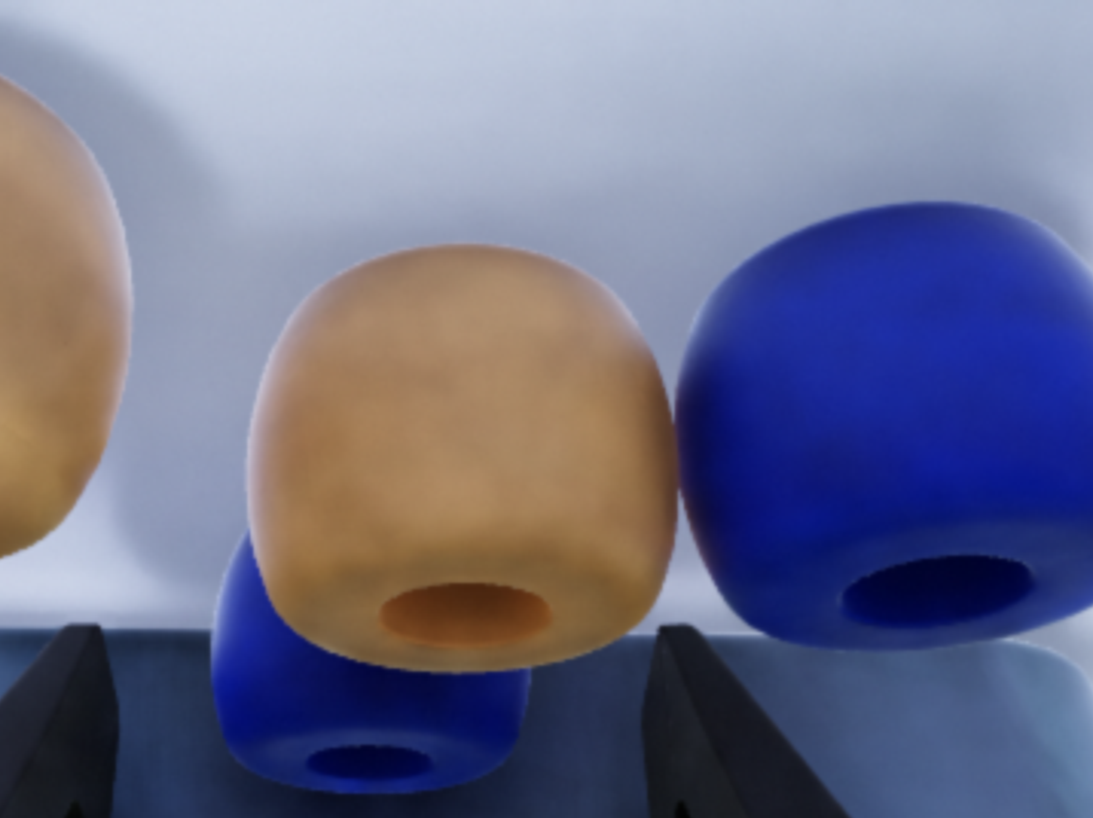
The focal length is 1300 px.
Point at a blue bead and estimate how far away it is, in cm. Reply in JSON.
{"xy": [923, 431], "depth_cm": 6.9}
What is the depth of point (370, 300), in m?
0.08
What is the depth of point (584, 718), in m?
0.13
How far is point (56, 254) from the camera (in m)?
0.07
